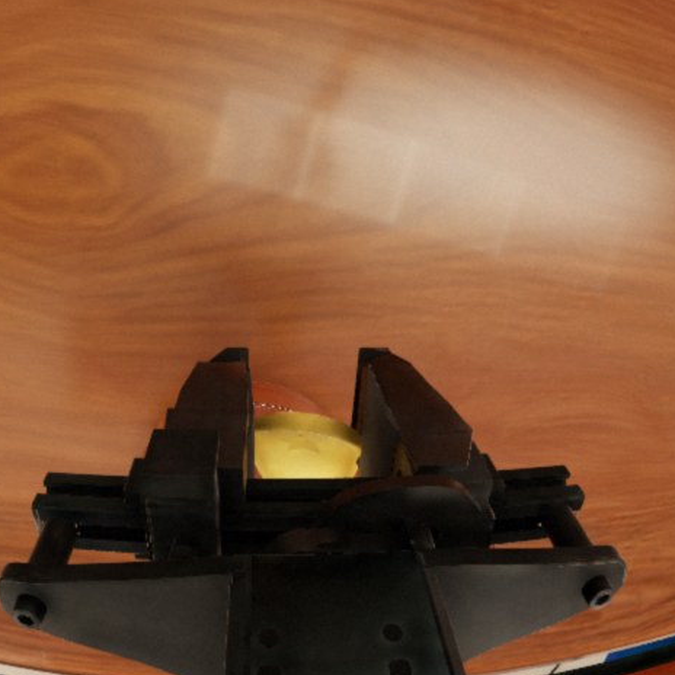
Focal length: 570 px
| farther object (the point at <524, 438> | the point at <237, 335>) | The point at <524, 438>. |
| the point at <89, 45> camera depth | 155 mm. |
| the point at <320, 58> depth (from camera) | 168 mm. |
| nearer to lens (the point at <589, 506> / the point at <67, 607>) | The point at <67, 607>. |
